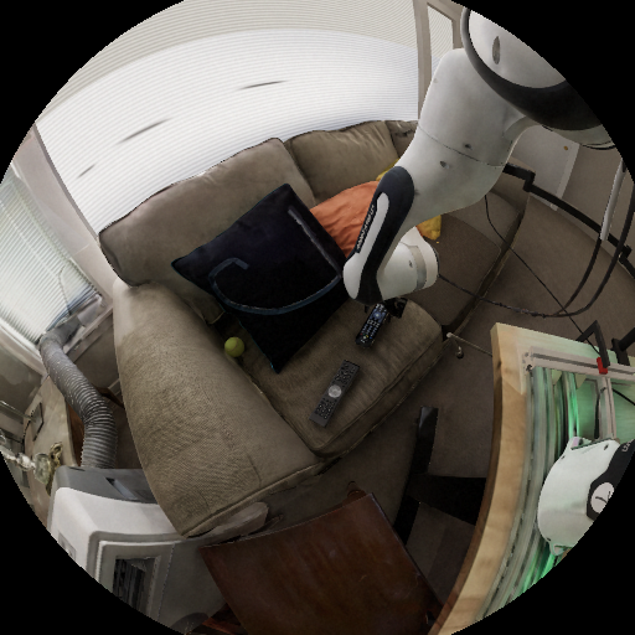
Could you estimate how far the navy blue pillow at x=258, y=264 is from the camera?
A) 55.2 cm
B) 18.9 cm
C) 32.3 cm
D) 11.1 cm
Answer: A) 55.2 cm
Say whether the black remote at x=373, y=321 is located less than 40 cm from the camera that shot this.
A) Yes
B) No
Answer: B) No
Report the depth value at the air conditioner hose at x=70, y=380.
A) 48.7 cm
B) 24.3 cm
C) 97.9 cm
Answer: A) 48.7 cm
The spot at x=107, y=331 and the spot at x=480, y=266: which one is nearer to the camera?
A) the spot at x=480, y=266
B) the spot at x=107, y=331
Answer: A) the spot at x=480, y=266
distance camera the spot at x=325, y=142
A) 43.8 cm
B) 126.4 cm
C) 25.8 cm
D) 74.4 cm
Answer: D) 74.4 cm
Range to the spot at x=385, y=201?
A) 12.4 cm
B) 24.6 cm
C) 49.0 cm
Answer: B) 24.6 cm
Please report the distance between the lens and the spot at x=383, y=540.
A) 13.6 cm
B) 28.6 cm
Answer: B) 28.6 cm
Let me know the depth of the spot at x=391, y=460.
A) 46.1 cm
B) 83.1 cm
C) 14.2 cm
D) 25.6 cm
Answer: B) 83.1 cm
